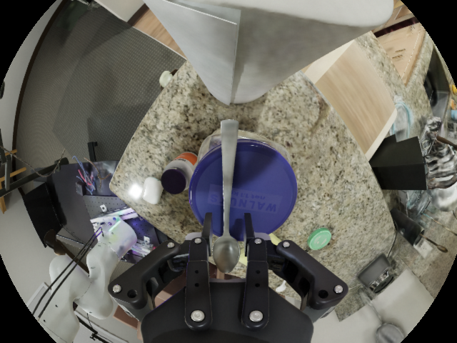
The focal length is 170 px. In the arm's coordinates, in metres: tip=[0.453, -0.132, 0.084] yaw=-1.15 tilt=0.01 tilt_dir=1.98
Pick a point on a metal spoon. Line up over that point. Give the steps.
Metal spoon: pixel (230, 256)
Where the gripper would land: (228, 218)
Offset right in the image ≈ 0.003 m
Offset up in the image ≈ -0.060 m
Image right, in the arm's axes = (cos(yaw), sin(yaw)) = (cos(-1.15), sin(-1.15)) = (0.408, -0.913)
Image up, in the arm's axes = (-sin(yaw), cos(yaw)) = (0.913, 0.408)
Move = offset right × image right + offset up × image up = 0.003 × (0.408, -0.913) + (-0.060) × (0.913, 0.408) = (-0.054, -0.027) m
Target = tip + move = (0.453, -0.132) + (-0.054, -0.027) = (0.399, -0.159) m
Distance to move = √((-0.054)² + (-0.027)²) = 0.060 m
Already lined up (within 0.02 m)? 0.060 ≥ 0.02, so no
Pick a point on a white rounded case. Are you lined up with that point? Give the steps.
White rounded case: pixel (153, 185)
Where the gripper would land: (228, 218)
Offset right in the image ≈ -0.160 m
Offset up in the image ≈ -0.036 m, ignoring height (the point only appears above the landing spot because of the viewpoint)
Image right, in the arm's axes = (cos(yaw), sin(yaw)) = (cos(-1.15), sin(-1.15)) = (0.408, -0.913)
Image up, in the arm's axes = (-sin(yaw), cos(yaw)) = (0.913, 0.408)
Move = offset right × image right + offset up × image up = -0.160 × (0.408, -0.913) + (-0.036) × (0.913, 0.408) = (-0.098, 0.131) m
Target = tip + move = (0.453, -0.132) + (-0.098, 0.131) = (0.355, -0.001) m
Distance to move = √((-0.098)² + 0.131²) = 0.164 m
Lined up (within 0.02 m)? 0.164 ≥ 0.02, so no
